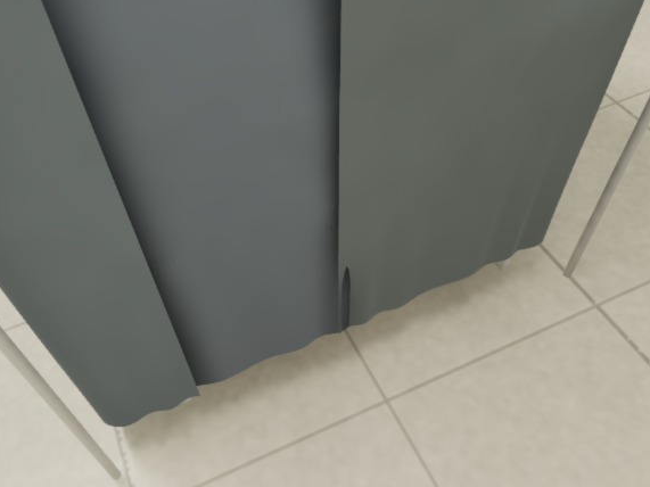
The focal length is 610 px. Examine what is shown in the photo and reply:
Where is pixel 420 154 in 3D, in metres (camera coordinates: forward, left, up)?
(1.052, -0.163, 0.153)

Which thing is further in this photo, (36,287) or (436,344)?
(436,344)

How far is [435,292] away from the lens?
1609 millimetres

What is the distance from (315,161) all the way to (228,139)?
6.45 inches

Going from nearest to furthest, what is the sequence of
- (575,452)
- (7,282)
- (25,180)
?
(25,180), (7,282), (575,452)

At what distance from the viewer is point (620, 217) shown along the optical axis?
1.763 m

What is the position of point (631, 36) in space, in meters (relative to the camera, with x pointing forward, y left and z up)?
(2.317, -1.123, 0.760)

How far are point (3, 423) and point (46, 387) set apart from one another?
55.1 cm

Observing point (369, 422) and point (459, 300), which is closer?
point (369, 422)

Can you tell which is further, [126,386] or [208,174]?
[126,386]

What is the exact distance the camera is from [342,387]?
1442mm

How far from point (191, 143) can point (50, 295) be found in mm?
318

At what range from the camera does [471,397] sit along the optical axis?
1.424 metres

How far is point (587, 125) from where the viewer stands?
1245 mm

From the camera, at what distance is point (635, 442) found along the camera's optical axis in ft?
4.453

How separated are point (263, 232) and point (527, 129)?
0.533 m

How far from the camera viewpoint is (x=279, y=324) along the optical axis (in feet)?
4.086

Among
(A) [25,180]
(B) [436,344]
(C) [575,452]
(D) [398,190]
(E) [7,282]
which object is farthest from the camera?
(B) [436,344]

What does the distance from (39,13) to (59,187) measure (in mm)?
229

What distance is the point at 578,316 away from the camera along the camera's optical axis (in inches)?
61.38

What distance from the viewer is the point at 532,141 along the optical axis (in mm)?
1190

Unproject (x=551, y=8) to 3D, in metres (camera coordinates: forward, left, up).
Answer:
(0.957, -0.346, 0.360)

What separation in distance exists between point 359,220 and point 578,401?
2.382 ft
